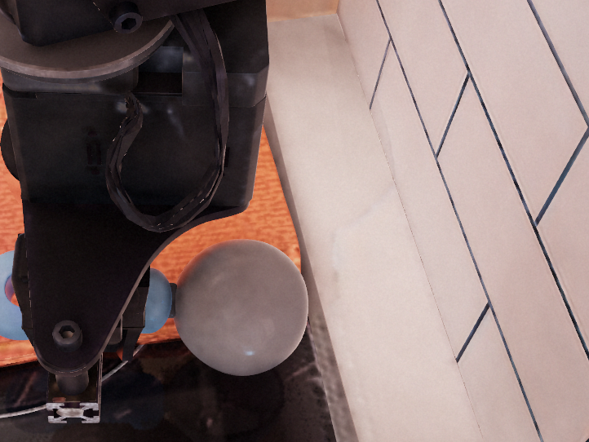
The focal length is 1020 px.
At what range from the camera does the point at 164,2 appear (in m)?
0.157

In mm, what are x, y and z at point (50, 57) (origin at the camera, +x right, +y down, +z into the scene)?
(-39, -26, 164)

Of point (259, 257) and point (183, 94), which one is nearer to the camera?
point (183, 94)

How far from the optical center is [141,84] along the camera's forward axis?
0.178 m

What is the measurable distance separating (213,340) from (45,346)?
0.250 feet

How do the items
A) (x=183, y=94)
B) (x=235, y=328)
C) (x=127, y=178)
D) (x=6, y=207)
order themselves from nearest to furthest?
1. (x=183, y=94)
2. (x=127, y=178)
3. (x=235, y=328)
4. (x=6, y=207)

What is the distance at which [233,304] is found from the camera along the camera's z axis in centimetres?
25.4

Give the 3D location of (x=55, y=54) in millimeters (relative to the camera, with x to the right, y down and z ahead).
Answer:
(-39, -27, 164)

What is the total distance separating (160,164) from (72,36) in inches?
1.47

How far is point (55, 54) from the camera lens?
16.4cm

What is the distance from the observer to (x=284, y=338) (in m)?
0.260

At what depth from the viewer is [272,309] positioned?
257mm

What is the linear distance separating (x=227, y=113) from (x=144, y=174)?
3.6 centimetres

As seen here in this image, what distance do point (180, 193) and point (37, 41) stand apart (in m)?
0.050

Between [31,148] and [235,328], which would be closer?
[31,148]

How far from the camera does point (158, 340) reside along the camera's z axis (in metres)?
0.289

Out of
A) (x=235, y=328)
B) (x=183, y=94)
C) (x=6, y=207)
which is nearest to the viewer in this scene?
(x=183, y=94)

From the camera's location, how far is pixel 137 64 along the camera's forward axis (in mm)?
171

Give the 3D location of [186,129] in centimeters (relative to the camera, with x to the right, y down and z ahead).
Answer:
(-2.0, -1.7, 18.6)

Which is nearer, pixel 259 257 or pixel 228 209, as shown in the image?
pixel 228 209

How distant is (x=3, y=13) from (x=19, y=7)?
0.012m

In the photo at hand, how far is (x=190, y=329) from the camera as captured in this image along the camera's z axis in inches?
10.20

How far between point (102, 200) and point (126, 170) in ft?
0.037
